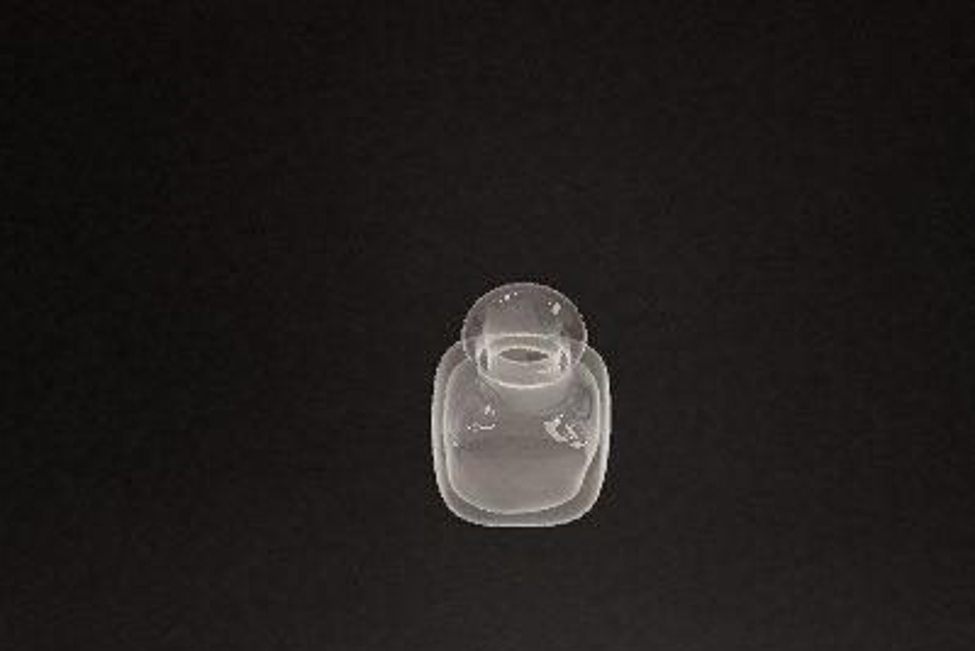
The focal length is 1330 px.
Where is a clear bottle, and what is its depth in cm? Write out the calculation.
Location: (552, 403)
Opposite edges: (432, 404), (608, 404)
Size in pixels = 608 - 432 = 176 px
Physical size ≈ 1.6 cm
Depth = focal length · physical size / size in pixels = 1330 · 1.6 / 176 = 12.1 cm
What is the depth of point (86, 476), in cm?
14.6
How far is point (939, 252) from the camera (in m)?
0.116
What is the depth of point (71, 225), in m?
0.113
